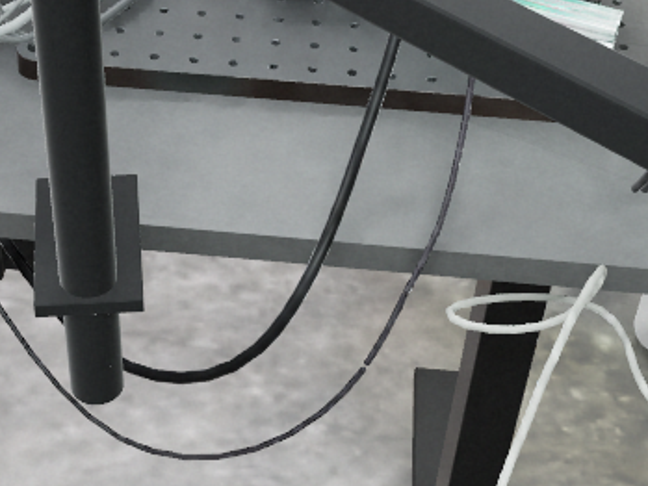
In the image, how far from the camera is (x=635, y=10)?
1031 mm

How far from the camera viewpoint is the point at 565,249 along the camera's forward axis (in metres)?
0.878

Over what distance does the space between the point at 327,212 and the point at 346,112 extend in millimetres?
95

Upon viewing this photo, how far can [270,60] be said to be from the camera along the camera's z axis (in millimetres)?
963

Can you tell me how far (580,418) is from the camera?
1.901 m

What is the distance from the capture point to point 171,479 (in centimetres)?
179.8

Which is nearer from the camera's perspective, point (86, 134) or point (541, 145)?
point (86, 134)

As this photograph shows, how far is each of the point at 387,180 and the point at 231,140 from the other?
0.330 feet

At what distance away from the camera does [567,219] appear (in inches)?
35.30

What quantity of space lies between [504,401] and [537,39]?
0.863 meters

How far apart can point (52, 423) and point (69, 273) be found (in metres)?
1.080

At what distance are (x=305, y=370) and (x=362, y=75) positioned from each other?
1014 millimetres

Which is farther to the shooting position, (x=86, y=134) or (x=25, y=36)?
(x=25, y=36)

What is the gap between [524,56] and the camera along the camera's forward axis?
1.649 feet

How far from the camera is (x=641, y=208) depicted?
908 millimetres

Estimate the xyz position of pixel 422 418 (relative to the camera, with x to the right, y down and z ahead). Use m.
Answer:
(0.117, 0.208, 1.778)

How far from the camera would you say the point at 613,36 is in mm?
970

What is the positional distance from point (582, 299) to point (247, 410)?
112.8 centimetres

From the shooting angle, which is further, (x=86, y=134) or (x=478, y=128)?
(x=478, y=128)

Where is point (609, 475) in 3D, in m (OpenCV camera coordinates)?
(0.349, 0.285, 1.839)

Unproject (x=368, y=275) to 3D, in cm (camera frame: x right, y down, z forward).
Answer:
(6.1, 4.5, 206.2)
